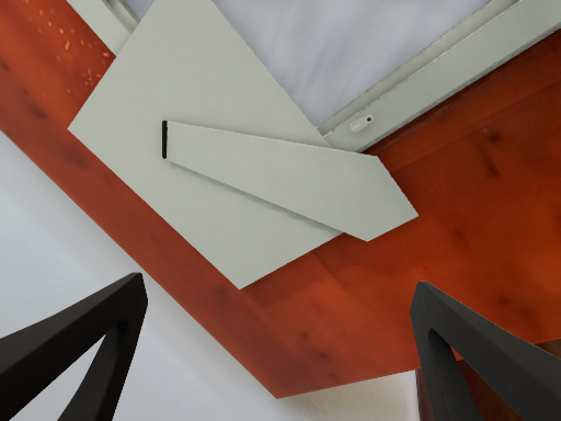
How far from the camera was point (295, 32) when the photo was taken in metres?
0.272

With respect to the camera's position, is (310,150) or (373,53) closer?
(373,53)

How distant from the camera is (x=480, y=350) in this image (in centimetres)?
7.8

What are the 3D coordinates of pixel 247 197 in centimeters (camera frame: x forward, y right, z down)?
(34.5, -3.3, -1.3)

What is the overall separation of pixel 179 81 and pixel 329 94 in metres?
0.128

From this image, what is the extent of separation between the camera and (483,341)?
77 millimetres

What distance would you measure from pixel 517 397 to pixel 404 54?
9.89 inches

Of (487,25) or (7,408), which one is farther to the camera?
(487,25)

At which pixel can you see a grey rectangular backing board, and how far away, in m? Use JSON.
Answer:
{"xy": [214, 182], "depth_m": 0.345}

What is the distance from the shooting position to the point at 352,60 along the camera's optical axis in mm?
273

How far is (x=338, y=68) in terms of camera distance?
27.9cm

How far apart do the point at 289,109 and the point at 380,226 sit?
5.24 inches

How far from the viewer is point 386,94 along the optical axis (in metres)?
0.268

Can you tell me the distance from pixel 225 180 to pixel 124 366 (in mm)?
244

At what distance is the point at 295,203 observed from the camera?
0.328 m

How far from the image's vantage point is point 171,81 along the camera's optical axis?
0.982 ft

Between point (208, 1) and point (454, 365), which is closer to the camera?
point (454, 365)

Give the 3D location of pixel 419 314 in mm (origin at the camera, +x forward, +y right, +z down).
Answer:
(110, 44, 33)
